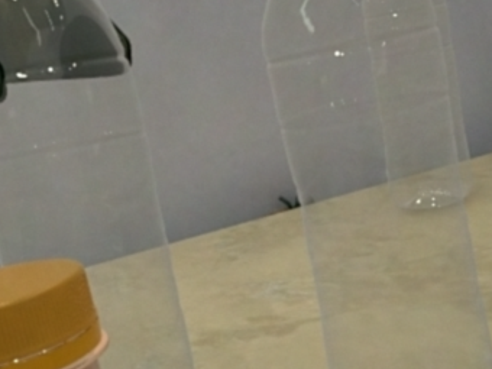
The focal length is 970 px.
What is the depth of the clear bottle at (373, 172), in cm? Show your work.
True size ≈ 5.5 cm
Edges: (296, 188), (457, 155)
Size in the image = √((457 − 296)² + (188 − 155)²) = 164 px
Depth = focal length × true size / size in the image = 970 × 5.5 / 164 = 32.5 cm
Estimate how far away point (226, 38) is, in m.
0.84
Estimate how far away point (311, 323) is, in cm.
51.5
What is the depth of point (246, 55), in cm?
84.6
